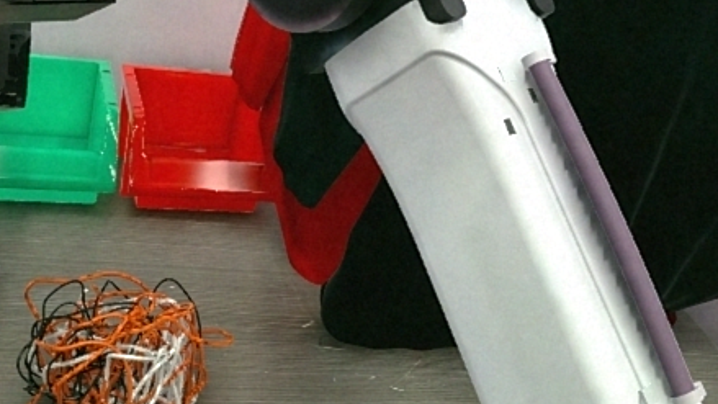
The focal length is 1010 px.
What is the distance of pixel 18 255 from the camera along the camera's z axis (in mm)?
746

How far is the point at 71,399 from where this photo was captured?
0.56m

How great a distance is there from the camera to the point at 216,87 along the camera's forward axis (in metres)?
0.97

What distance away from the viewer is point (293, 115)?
20.43 inches

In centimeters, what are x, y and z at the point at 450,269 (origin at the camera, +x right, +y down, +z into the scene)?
(2.9, 2.1, 31.8)

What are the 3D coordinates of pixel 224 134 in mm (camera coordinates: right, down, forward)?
(-130, -67, 993)

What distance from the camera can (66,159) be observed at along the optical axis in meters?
0.80

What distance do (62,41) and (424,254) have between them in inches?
28.17

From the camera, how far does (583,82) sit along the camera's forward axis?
0.59 meters

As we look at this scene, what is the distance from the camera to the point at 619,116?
1.983 ft

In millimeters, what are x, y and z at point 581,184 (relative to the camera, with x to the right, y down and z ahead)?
(70, -6, 313)

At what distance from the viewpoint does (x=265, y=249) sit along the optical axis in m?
0.82

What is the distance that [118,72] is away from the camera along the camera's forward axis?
97.7 centimetres
